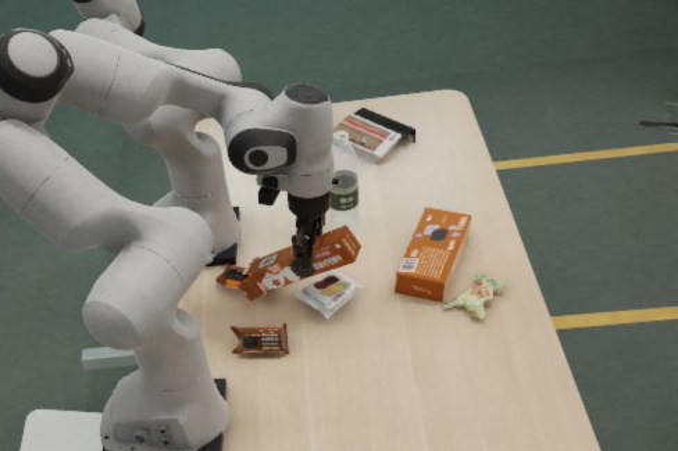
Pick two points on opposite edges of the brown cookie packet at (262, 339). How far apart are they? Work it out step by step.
Actual span ≈ 8.8 cm
Endpoints: (239, 341), (287, 338)
Span in pixels = √((287 − 239)² + (341 − 338)²) = 48 px
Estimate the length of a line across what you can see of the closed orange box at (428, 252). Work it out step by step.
Actual span ≈ 10.0 cm
Endpoints: (408, 244), (456, 263)
Span in pixels = √((456 − 408)² + (263 − 244)²) = 52 px
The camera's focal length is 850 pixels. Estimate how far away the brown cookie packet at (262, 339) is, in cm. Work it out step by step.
Distance = focal length × actual span / span in pixels = 850 × 8.8 / 48 = 155.8 cm
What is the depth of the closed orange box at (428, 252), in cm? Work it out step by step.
Distance = focal length × actual span / span in pixels = 850 × 10.0 / 52 = 163.5 cm
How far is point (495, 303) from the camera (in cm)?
159.6
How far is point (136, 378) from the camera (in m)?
1.414
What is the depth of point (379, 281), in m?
1.678
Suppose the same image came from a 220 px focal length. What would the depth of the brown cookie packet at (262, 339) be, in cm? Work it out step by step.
Distance = focal length × actual span / span in pixels = 220 × 8.8 / 48 = 40.3 cm
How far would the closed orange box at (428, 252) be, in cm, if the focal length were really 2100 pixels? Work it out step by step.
Distance = focal length × actual span / span in pixels = 2100 × 10.0 / 52 = 403.8 cm
